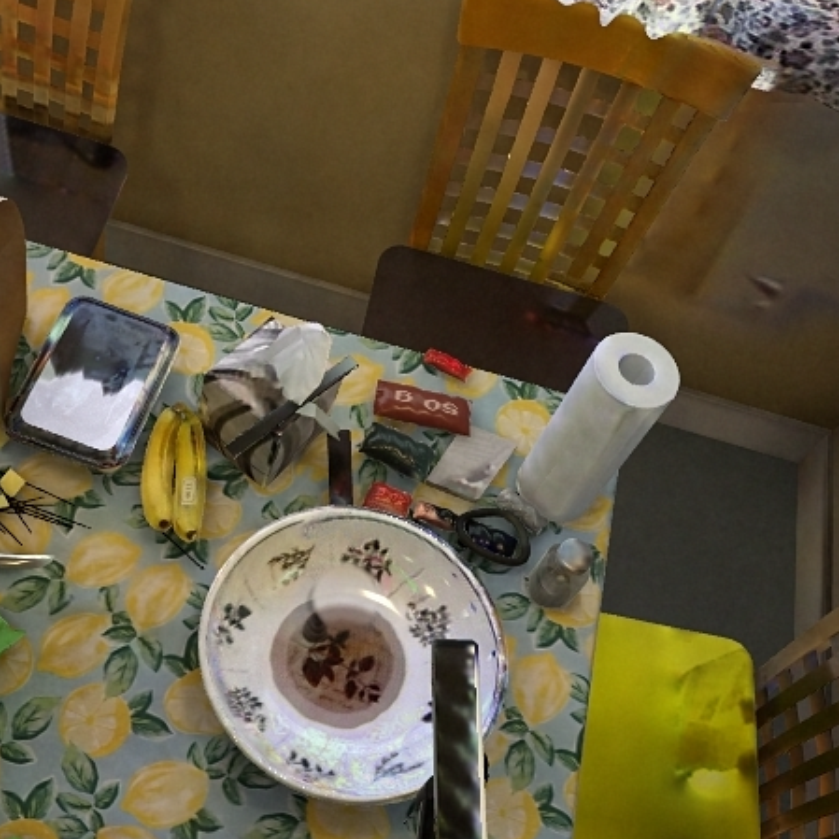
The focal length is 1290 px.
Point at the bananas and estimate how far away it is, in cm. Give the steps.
Location: (191, 447)
Opposite edges: (142, 471), (205, 471)
Size in the image = 205 - 142 = 63 px
True size: about 7.3 cm
Distance = focal length * true size / size in the image = 1290 * 7.3 / 63 = 149.5 cm
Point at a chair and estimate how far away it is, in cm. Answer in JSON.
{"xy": [428, 311], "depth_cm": 207.9}
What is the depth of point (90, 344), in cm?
154.3
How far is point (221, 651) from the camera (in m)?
1.39
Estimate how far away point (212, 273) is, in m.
2.57
